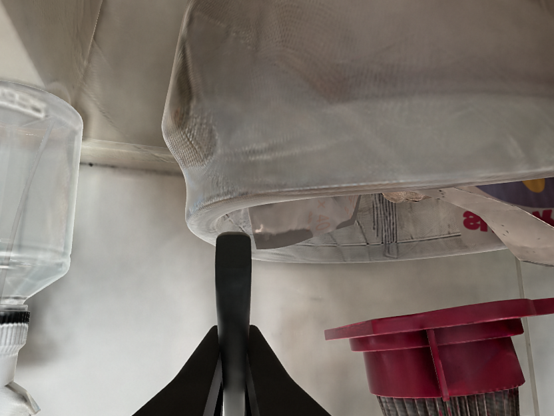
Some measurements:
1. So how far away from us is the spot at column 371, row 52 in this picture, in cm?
Roughly 15.2 centimetres.
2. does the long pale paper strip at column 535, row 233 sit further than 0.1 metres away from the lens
yes
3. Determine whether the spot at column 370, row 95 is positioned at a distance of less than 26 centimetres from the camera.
yes
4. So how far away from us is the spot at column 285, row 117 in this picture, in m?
0.156 metres.
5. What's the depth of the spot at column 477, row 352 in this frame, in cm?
17.8 centimetres or so.
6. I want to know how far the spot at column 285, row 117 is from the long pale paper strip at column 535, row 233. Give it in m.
Around 0.214 metres, point to point.
